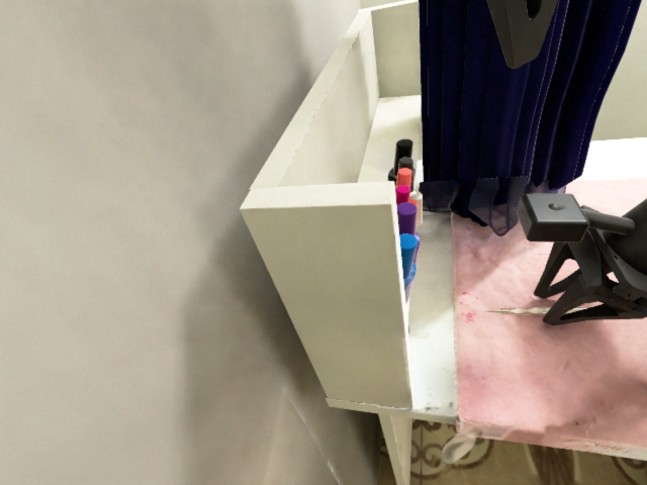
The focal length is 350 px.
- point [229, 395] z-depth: 0.272 m
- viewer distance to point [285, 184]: 0.225 m
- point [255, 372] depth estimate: 0.311 m
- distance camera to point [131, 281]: 0.184 m
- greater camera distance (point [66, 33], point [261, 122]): point [261, 122]
